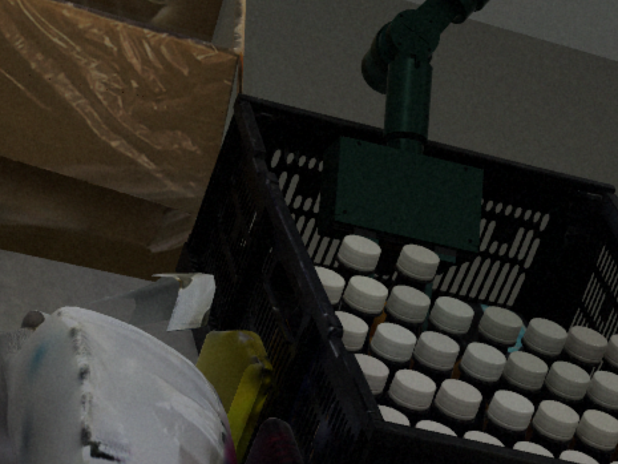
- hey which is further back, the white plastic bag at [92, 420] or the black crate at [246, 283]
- the black crate
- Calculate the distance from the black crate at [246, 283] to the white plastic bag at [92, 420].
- 0.39 meters
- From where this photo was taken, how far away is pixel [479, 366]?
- 2.47 meters
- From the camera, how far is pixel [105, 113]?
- 3.27 meters
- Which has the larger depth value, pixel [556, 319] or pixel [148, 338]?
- pixel [556, 319]
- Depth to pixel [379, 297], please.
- 2.52 meters
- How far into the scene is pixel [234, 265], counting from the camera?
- 2.69 meters
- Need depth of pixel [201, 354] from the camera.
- 2.59 meters
